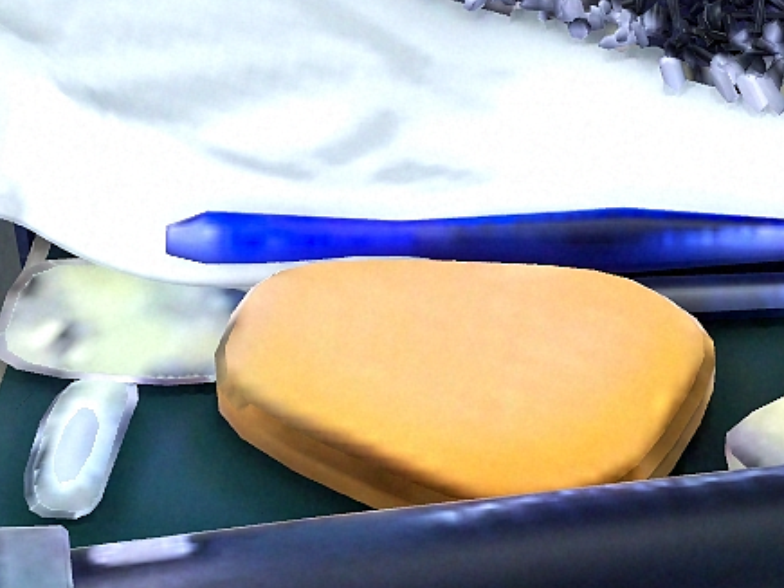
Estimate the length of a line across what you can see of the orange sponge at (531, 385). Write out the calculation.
Real span ≈ 8.4 cm
Edges: (216, 385), (713, 385)
Apparent span = 713 - 216 = 497 px
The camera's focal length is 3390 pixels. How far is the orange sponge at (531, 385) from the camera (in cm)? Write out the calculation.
Distance from the camera = focal length * real span / apparent span = 3390 * 8.4 / 497 = 57.3 cm
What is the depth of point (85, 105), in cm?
63.1
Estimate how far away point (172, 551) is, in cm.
51.3
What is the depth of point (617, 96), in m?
0.633
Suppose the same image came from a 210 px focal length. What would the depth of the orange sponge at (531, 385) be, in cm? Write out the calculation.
Distance from the camera = focal length * real span / apparent span = 210 * 8.4 / 497 = 3.5 cm
